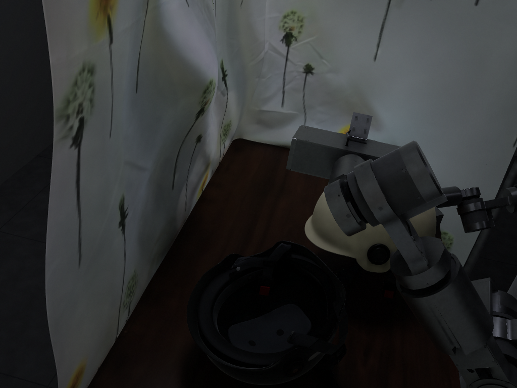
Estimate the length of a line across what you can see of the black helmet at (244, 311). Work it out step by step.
Real span: about 25.6 cm
Edge pixels: (186, 309), (347, 315)
Span in pixels = sqrt((347 - 186)^2 + (315 - 309)^2) = 161 px
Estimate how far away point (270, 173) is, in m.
1.384
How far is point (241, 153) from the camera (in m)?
1.454
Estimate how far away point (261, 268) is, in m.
0.892
